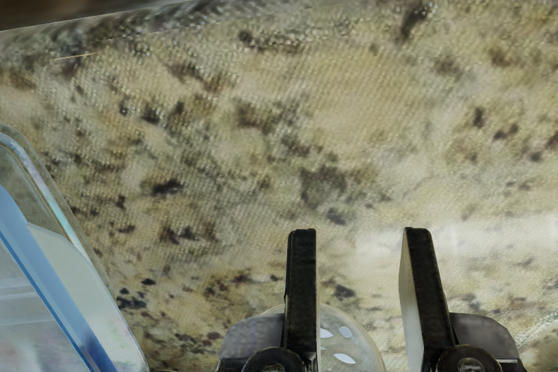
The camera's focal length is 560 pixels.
How far should the hand move laterally to line up with the spot at (22, 20)? In centimetres, please. Use a full sentence.
=> The TCP must translate sideways to align with the spot at (22, 20), by 17.5 cm to the left.
depth from camera for the spot at (9, 247)
In centimetres, please. Tell me briefly.
=> The depth at the spot at (9, 247) is 18.5 cm.
If I wanted my jaws lined up with the spot at (9, 247), how far would I slide sideways? In centimetres, please. Use a full sentence.
=> Relative to the jaws, the side-to-side position of the spot at (9, 247) is 11.2 cm to the left.
Is the spot at (22, 20) beyond where the jaws end up after a 30 cm advance along their pointing direction?
=> no
